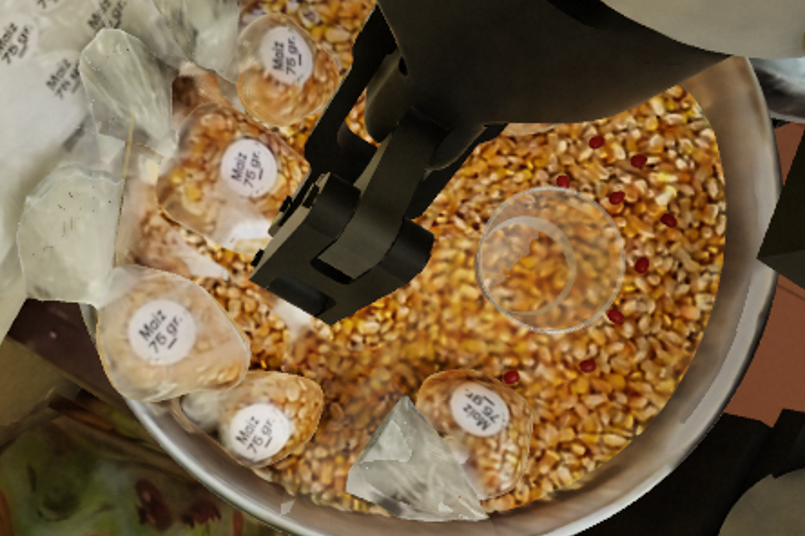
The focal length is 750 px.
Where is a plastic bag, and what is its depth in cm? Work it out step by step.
Position in the image: (13, 210)
Endpoints: (7, 94), (156, 401)
Apparent span = √((156 - 7)² + (401 - 94)²) = 341 px
Actual span ≈ 15.1 cm
Depth = focal length · actual span / apparent span = 750 · 15.1 / 341 = 33.2 cm
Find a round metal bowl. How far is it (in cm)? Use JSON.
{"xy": [711, 366], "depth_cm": 39.9}
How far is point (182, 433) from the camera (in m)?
0.39
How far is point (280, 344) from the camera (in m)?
0.44
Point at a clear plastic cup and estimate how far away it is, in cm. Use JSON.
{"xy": [521, 223], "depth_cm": 44.3}
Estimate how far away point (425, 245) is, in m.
0.14
